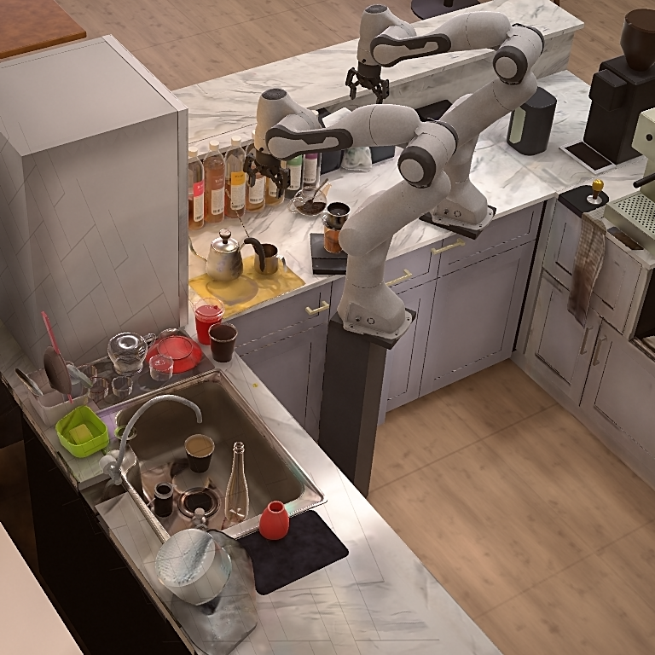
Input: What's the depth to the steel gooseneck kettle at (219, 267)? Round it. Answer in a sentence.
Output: Its depth is about 4.1 m.
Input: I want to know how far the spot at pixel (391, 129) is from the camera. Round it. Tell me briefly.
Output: Approximately 3.5 m.
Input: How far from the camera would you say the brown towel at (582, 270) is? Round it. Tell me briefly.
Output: Maybe 4.6 m.
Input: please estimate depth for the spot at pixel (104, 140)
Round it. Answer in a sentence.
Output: I'd estimate 3.3 m.
